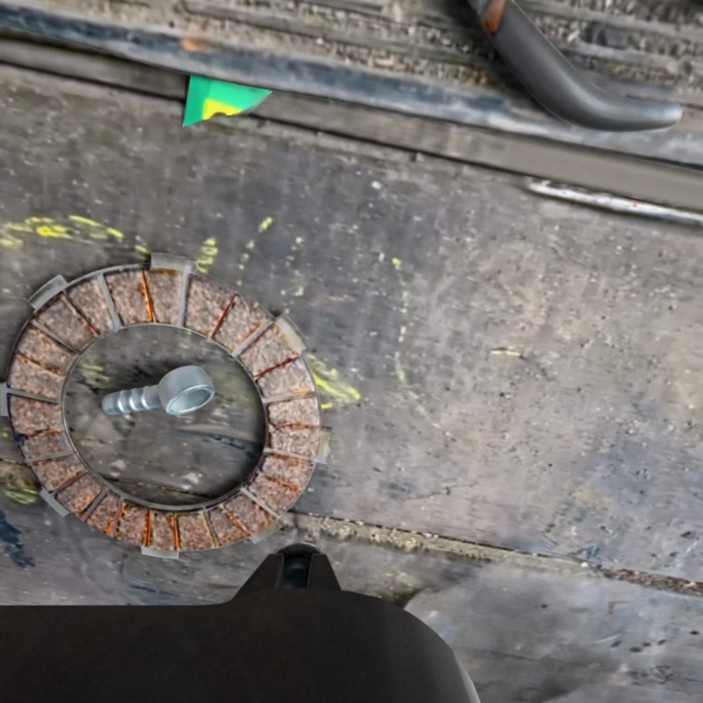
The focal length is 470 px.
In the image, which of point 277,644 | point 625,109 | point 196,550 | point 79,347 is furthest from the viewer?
point 196,550

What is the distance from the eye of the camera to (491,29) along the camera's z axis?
118 millimetres

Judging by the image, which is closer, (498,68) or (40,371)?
(498,68)

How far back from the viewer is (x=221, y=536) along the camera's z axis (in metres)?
0.175

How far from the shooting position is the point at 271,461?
0.165 m

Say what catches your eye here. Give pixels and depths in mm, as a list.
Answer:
- brown friction clutch disc (179,294): 148 mm
- green scrap (206,101): 131 mm
- small grey hose fitting (178,386): 144 mm

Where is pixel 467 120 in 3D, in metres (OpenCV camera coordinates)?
(0.032, -0.064, 0.131)

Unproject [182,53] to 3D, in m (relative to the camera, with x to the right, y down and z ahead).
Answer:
(-0.045, -0.079, 0.125)

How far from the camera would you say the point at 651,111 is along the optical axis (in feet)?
0.400

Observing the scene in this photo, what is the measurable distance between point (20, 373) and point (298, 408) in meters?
0.092

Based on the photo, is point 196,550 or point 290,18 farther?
point 196,550

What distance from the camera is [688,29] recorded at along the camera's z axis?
0.123m

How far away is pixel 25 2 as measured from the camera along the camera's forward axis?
0.399 ft

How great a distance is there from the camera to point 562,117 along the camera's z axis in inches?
4.99

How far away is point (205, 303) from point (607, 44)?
13.3cm

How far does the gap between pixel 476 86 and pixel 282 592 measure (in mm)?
136

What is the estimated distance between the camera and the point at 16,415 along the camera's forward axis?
161 millimetres

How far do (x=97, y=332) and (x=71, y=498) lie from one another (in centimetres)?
6.5
